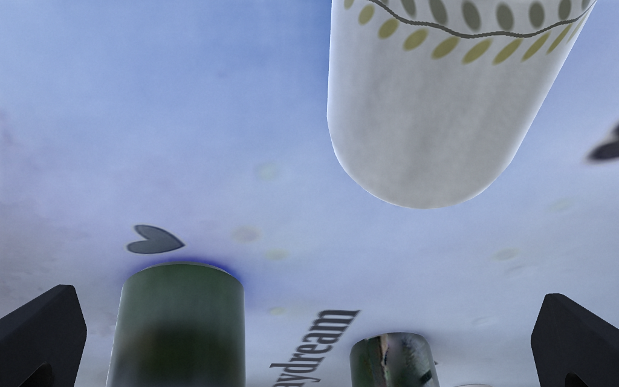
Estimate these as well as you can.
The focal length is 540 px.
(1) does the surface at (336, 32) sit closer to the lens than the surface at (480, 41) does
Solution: No.
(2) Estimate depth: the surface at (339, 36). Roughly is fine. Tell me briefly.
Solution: 13 cm or so.
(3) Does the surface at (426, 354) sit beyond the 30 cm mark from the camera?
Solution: Yes.
